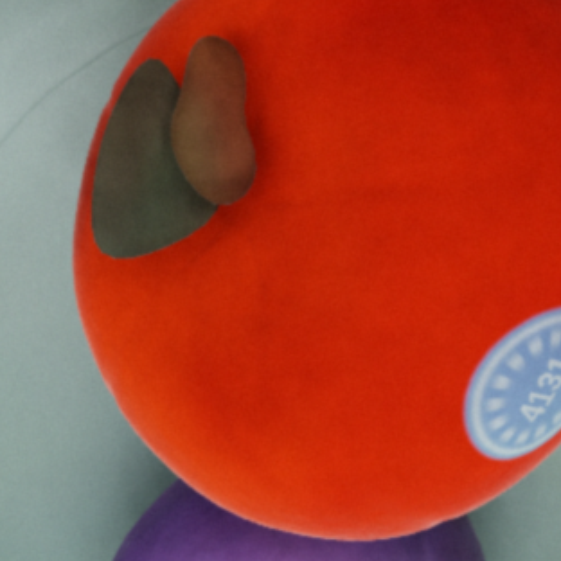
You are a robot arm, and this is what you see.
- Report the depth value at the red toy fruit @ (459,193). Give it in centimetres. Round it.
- 11 centimetres
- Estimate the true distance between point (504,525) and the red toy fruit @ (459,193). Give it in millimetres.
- 124 millimetres
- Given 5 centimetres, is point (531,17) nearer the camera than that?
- nope
